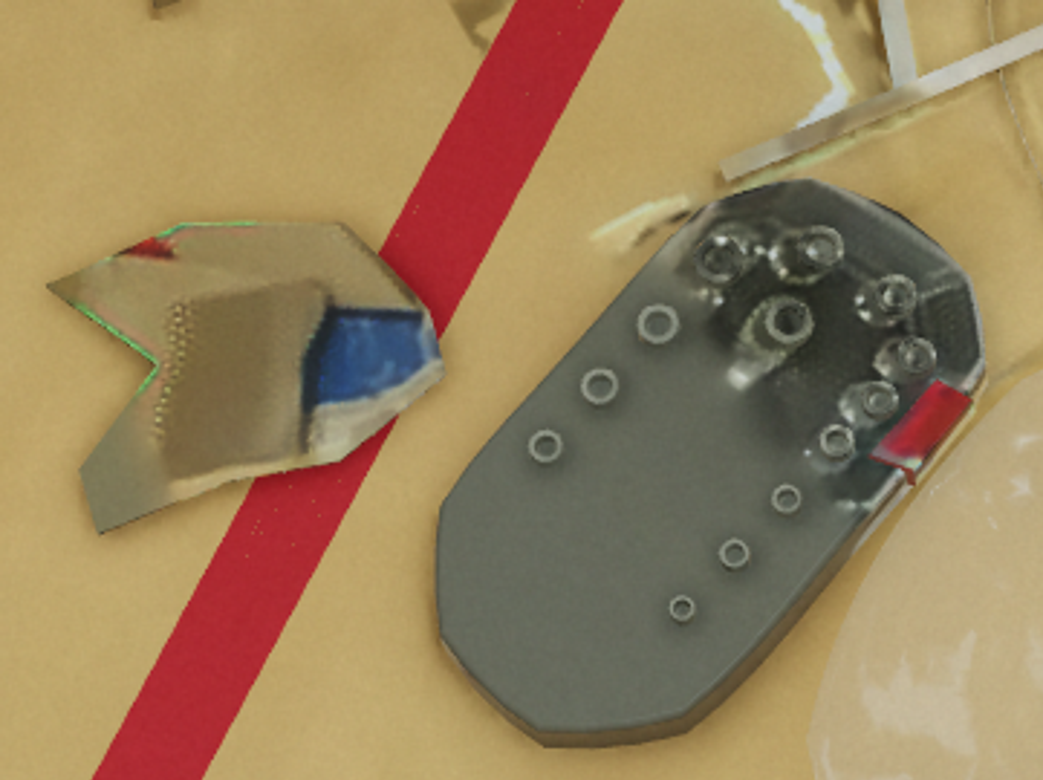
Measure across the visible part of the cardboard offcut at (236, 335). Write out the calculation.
Physical span ≈ 14.0 cm
Edges: (202, 222), (278, 473)
Apparent span = √((278 − 202)² + (473 − 222)²) = 262 px
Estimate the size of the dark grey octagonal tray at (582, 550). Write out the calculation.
Physical span ≈ 32.7 cm
Edges: (488, 704), (915, 225)
Apparent span = √((915 − 488)² + (704 − 225)²) = 642 px
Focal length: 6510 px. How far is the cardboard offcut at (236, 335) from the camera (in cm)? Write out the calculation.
Depth = focal length × physical span / apparent span = 6510 × 14.0 / 262 = 347.9 cm
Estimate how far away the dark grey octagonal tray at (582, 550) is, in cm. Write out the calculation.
Depth = focal length × physical span / apparent span = 6510 × 32.7 / 642 = 331.6 cm
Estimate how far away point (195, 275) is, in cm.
332.7
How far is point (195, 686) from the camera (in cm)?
328.0
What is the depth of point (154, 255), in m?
3.334
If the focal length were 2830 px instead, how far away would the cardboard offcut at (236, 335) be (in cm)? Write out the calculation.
Depth = focal length × physical span / apparent span = 2830 × 14.0 / 262 = 151.2 cm
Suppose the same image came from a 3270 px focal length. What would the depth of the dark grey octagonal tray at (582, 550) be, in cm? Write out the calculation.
Depth = focal length × physical span / apparent span = 3270 × 32.7 / 642 = 166.6 cm
